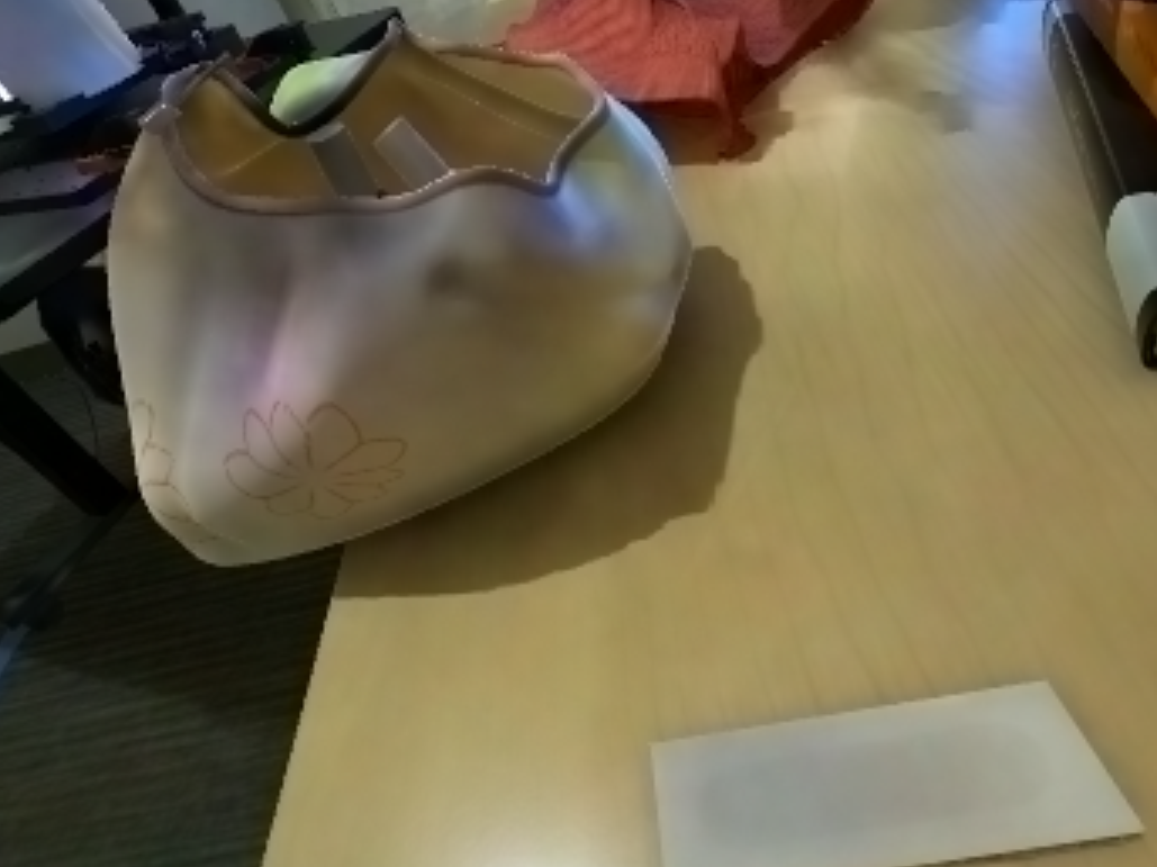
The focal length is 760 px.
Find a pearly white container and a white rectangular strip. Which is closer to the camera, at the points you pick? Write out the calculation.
Pearly white container: at (463, 288), depth ≈ 19.9 cm
White rectangular strip: at (963, 791), depth ≈ 16.3 cm
Comparison: 16.3 < 19.9
Closer to the camera: white rectangular strip
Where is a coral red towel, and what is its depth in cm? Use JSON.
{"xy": [787, 1], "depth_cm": 49.4}
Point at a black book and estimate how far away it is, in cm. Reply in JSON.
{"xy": [1151, 244], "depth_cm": 23.7}
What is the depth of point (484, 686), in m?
0.21
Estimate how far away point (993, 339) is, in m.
0.26
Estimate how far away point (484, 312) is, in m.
0.20
